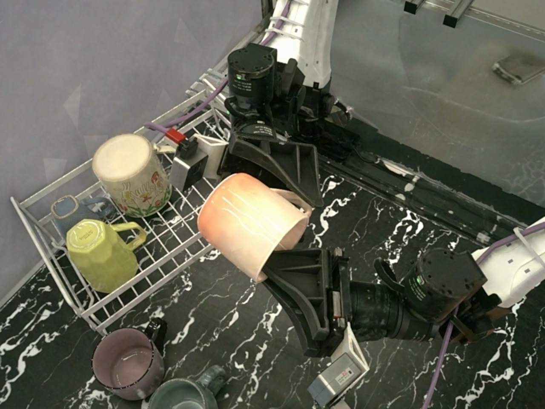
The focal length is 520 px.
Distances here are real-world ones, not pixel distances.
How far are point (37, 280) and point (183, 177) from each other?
46.3cm

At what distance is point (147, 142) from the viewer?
0.859 metres

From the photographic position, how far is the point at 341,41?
119.9 cm

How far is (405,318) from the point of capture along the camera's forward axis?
54.3cm

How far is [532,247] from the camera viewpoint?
535mm

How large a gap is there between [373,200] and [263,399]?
1.323ft

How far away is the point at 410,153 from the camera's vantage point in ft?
3.322

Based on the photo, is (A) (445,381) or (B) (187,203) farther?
(B) (187,203)

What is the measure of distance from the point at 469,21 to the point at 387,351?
0.824m

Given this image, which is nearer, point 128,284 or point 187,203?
point 128,284

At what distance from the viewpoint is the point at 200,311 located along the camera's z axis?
2.816 ft

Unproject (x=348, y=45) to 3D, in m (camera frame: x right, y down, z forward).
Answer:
(0.176, -0.366, 1.191)

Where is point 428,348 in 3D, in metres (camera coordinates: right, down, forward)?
(0.242, 0.224, 0.806)

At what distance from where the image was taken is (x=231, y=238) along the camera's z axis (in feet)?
1.691

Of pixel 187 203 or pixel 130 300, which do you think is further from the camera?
pixel 187 203

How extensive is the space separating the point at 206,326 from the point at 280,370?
13.9 cm

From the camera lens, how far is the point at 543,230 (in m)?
0.531
